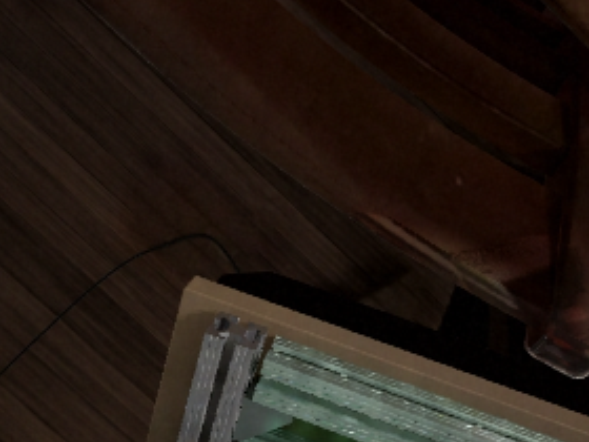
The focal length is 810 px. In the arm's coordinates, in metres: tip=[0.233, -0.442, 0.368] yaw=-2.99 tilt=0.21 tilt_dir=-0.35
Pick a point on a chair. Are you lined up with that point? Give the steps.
Chair: at (451, 186)
Spot straight below the gripper: (445, 2)
Gap right in the picture ~ 0.016 m
Gap up in the picture ~ -0.069 m
Picture right, in the arm's axes = (cos(yaw), sin(yaw)) = (cos(-2.99), sin(-2.99)) = (-0.989, -0.151)
Picture up, in the arm's axes = (-sin(yaw), cos(yaw)) = (0.151, -0.989)
Move = gap right * picture right + gap up * picture up = 0.016 * (-0.989, -0.151) + (-0.069) * (0.151, -0.989) = (-0.026, 0.066) m
Goal = tip + move = (0.233, -0.442) + (-0.026, 0.066) = (0.207, -0.376) m
Distance to move = sqrt((-0.026)**2 + 0.066**2) = 0.071 m
Lined up (within 0.02 m)? 0.071 >= 0.02, so no
